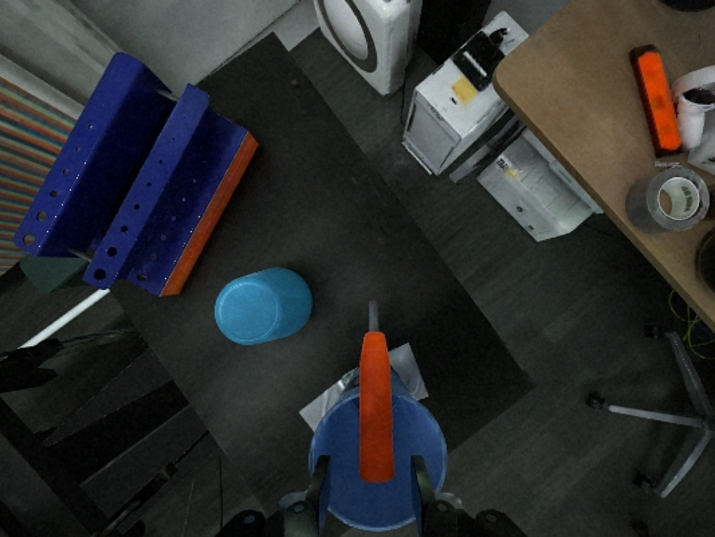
point (322, 367) to the grey tape roll at pixel (690, 212) straight line ... 0.697 m
camera range to the grey tape roll at pixel (690, 212) ... 0.517 m
distance from camera to point (458, 232) ... 1.296 m
dist point (387, 486) to point (458, 232) ... 1.191 m
point (322, 367) camera distance ... 0.336 m
point (510, 91) depth from viewpoint ... 0.582 m
point (576, 436) camera depth ... 1.243 m
